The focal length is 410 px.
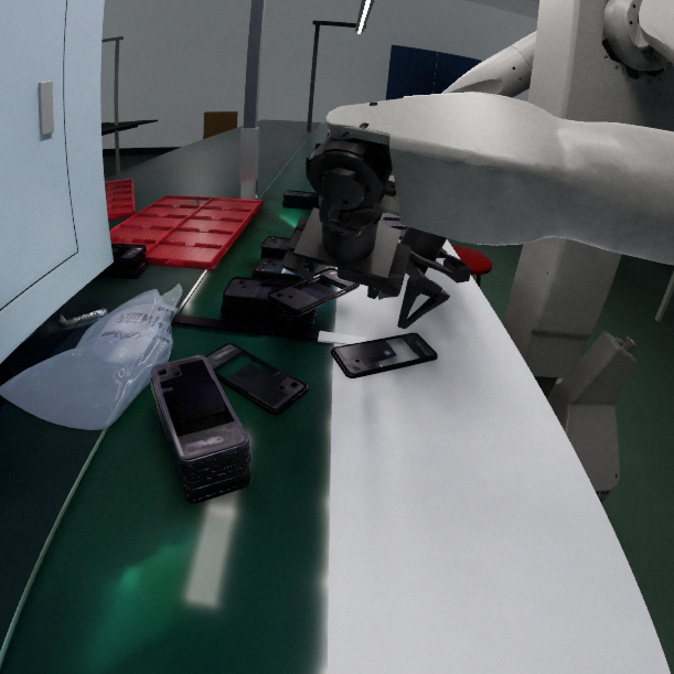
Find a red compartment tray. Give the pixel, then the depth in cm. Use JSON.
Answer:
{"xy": [169, 226], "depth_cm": 99.7}

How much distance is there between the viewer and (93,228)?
21.66 inches

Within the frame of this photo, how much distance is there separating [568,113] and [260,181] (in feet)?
4.22

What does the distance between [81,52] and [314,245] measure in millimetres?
449

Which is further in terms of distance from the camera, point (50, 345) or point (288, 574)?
point (50, 345)

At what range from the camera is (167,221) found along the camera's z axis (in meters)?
1.06

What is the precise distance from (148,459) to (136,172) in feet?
5.60

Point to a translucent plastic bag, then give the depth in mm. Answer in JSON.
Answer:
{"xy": [107, 371], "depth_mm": 482}

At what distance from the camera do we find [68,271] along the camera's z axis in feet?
1.66

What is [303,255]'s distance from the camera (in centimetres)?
41.9

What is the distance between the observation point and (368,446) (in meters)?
0.47

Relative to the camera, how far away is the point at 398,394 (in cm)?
55.6

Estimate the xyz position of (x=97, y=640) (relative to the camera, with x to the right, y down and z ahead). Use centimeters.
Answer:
(-20.2, 26.7, 24.1)

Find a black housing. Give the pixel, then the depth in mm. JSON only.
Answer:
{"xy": [361, 352], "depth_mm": 622}

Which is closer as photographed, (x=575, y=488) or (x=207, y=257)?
(x=575, y=488)

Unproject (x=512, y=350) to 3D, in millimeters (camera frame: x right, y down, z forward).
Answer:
(305, 28, 668)

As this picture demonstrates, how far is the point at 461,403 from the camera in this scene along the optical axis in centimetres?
54.7

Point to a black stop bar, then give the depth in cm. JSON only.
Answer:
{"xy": [282, 333], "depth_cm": 65.1}

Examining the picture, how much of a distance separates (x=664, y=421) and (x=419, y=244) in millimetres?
1916

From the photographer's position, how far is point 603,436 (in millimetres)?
915

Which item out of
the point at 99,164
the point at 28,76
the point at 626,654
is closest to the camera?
the point at 626,654
